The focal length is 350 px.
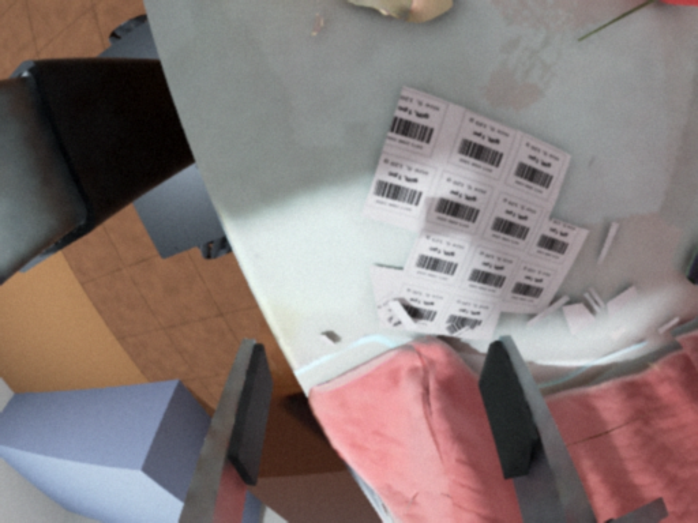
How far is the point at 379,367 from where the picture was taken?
0.840 ft

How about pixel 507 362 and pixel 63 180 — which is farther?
pixel 63 180

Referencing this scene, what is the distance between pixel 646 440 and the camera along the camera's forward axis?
0.204 meters

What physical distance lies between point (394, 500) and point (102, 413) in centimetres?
174.4

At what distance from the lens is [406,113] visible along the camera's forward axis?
0.577ft

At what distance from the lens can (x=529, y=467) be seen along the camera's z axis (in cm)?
7.6

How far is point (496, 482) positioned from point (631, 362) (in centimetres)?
22.7

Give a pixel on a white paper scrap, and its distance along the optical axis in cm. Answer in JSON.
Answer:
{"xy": [575, 324], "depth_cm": 24.7}

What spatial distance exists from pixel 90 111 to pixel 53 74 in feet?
0.147

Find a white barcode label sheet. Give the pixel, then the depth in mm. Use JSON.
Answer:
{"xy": [502, 230], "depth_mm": 209}

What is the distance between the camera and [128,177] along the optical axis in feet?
0.772

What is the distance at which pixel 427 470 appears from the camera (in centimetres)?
21.2

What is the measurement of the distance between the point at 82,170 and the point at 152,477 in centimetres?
136.5

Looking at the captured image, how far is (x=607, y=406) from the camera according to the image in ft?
0.830

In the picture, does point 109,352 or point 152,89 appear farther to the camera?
point 109,352

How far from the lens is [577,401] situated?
10.63 inches

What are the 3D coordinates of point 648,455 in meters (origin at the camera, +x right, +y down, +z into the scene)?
(0.261, 0.169, 0.189)

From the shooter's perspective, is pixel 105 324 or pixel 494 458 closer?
pixel 494 458

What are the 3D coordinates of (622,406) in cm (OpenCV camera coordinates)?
(26.6, 14.1, 24.4)
